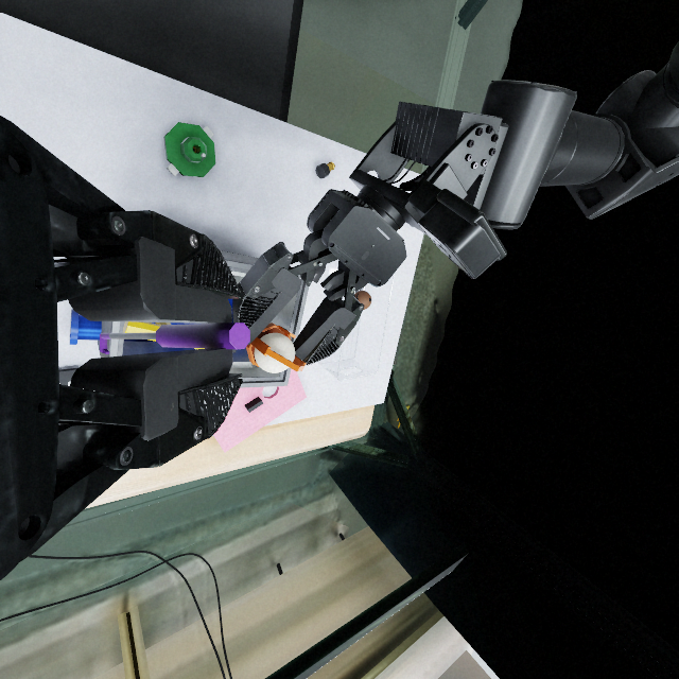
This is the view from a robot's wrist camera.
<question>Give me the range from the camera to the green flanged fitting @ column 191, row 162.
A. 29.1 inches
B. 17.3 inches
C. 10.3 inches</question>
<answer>B.</answer>
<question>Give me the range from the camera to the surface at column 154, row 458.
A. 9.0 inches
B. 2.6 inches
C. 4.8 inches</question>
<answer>C.</answer>
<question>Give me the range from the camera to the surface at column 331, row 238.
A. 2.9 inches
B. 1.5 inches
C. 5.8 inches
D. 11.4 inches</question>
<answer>D.</answer>
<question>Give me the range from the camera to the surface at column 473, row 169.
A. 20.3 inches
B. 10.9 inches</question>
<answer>B.</answer>
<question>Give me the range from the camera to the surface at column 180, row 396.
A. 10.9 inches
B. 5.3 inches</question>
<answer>B.</answer>
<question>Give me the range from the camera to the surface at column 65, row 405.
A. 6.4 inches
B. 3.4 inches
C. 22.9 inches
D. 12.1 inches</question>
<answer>B.</answer>
